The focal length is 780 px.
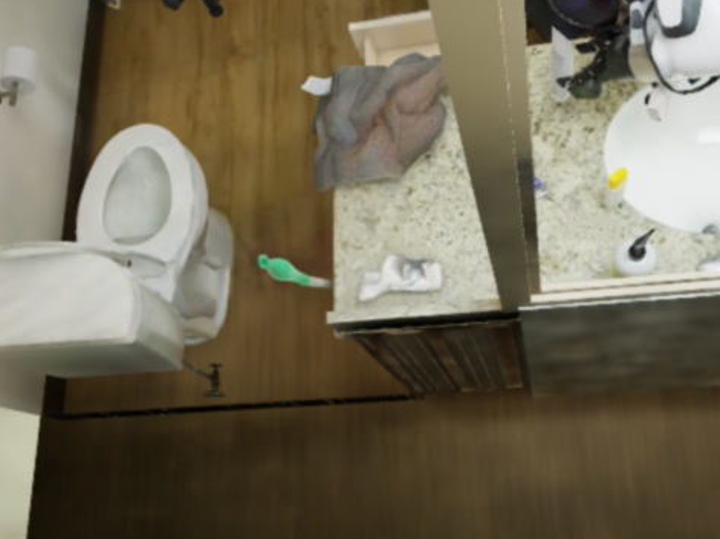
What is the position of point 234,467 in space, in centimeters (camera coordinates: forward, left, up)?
(229.6, 36.7, -58.3)

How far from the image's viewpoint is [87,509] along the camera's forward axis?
7.750 ft

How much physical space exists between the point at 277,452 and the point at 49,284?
2.891 feet

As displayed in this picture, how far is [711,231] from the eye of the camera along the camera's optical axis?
151.1 cm

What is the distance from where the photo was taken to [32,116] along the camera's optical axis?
2478 mm

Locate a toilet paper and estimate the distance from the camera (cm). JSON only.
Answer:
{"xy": [25, 69], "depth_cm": 228.8}

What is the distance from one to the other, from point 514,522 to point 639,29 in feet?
4.458

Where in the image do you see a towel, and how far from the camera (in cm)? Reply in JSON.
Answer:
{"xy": [363, 130], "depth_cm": 154.6}

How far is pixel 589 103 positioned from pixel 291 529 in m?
1.420

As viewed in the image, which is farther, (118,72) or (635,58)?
(118,72)

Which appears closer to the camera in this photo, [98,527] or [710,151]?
[710,151]

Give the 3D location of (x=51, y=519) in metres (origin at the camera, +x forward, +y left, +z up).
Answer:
(2.379, 0.932, -0.757)

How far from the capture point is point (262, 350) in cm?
239.1

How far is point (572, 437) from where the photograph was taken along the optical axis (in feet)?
6.899

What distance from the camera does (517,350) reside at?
1.661 m

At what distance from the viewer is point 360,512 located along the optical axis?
2173 mm

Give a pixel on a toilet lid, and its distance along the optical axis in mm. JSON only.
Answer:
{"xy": [159, 267], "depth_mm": 1967}

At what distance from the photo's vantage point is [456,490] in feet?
6.990

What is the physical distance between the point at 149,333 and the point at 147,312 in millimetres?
52
